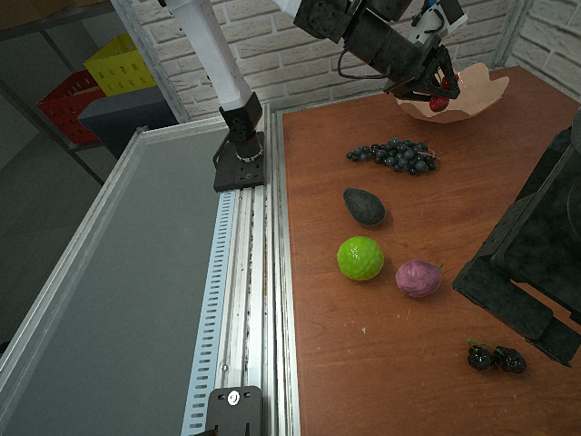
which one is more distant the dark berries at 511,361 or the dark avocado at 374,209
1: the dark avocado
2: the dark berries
1: the dark avocado
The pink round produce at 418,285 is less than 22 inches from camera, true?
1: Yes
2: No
1: Yes
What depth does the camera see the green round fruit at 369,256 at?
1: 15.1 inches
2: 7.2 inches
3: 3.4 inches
1: 15.1 inches
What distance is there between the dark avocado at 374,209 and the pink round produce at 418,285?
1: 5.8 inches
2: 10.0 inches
1: 5.8 inches
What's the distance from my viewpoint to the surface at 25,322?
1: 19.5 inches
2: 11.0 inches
1: 19.5 inches
